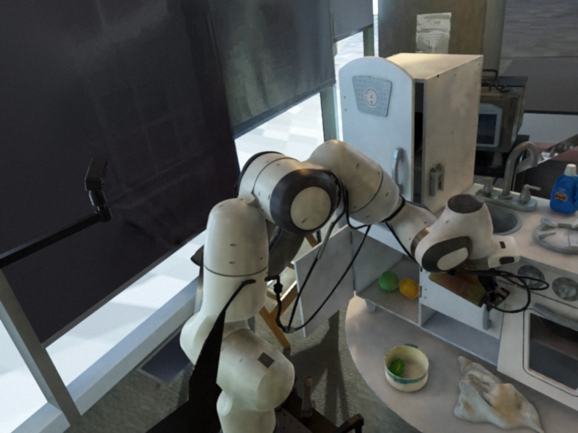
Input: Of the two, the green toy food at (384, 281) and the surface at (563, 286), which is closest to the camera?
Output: surface at (563, 286)
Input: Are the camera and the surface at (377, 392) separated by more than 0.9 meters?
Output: Yep
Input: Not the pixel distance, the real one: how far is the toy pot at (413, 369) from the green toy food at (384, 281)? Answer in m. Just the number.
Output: 0.306
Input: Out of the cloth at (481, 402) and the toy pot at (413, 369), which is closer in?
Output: cloth
